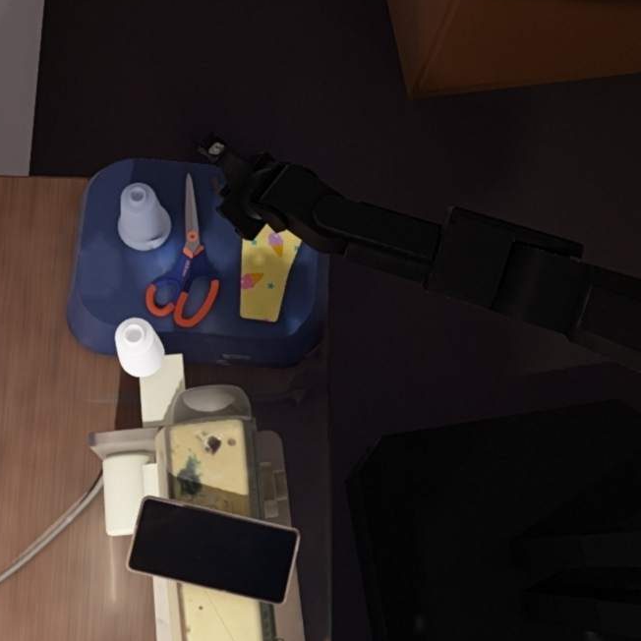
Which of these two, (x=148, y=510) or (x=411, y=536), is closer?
(x=148, y=510)

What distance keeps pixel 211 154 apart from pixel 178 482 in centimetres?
40.3

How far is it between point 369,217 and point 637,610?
0.658m

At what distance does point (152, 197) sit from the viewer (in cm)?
117.1

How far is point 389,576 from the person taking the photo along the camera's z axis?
1.735m

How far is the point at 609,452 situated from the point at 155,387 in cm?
108.2

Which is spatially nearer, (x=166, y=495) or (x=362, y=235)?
(x=166, y=495)

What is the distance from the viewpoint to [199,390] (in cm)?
103.4

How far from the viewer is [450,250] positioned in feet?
3.508

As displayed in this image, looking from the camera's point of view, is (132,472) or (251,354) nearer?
(132,472)

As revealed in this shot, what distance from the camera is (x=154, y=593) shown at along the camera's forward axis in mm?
1161

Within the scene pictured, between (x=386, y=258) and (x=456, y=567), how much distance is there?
87.2 cm

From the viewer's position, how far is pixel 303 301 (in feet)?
4.140

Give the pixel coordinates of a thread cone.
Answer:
[143,220]

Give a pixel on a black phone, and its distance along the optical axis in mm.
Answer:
(197,546), 956 mm

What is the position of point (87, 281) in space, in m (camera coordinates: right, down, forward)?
(-0.316, -0.053, 1.238)

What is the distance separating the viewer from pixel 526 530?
1782 millimetres

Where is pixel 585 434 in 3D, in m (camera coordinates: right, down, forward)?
(0.520, 0.222, 1.840)

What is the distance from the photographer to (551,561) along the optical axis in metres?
1.568
